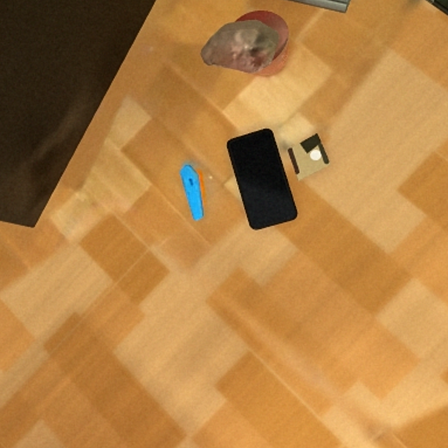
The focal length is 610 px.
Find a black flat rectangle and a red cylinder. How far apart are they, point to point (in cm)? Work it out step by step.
Black flat rectangle: at (262, 186), depth ≈ 95.2 cm
Red cylinder: at (239, 39), depth ≈ 81.3 cm
Offset across the image ≈ 20.6 cm
Depth offset = 95.2 − 81.3 = 13.9 cm
Straight-line distance = √(offset across the image² + depth offset²) = √(20.6² + 13.9²) = 24.9 cm
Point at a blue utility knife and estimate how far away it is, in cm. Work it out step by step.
Position in the image: (190, 180)
Edge pixels: (186, 164), (201, 217)
Size in pixels = √((201 − 186)² + (217 − 164)²) = 55 px
Real size ≈ 8.9 cm
Distance from the camera = focal length × real size / size in pixels = 610 × 8.9 / 55 = 98.7 cm
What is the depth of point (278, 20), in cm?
84.8
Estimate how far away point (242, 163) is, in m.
0.966
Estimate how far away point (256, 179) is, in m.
0.956
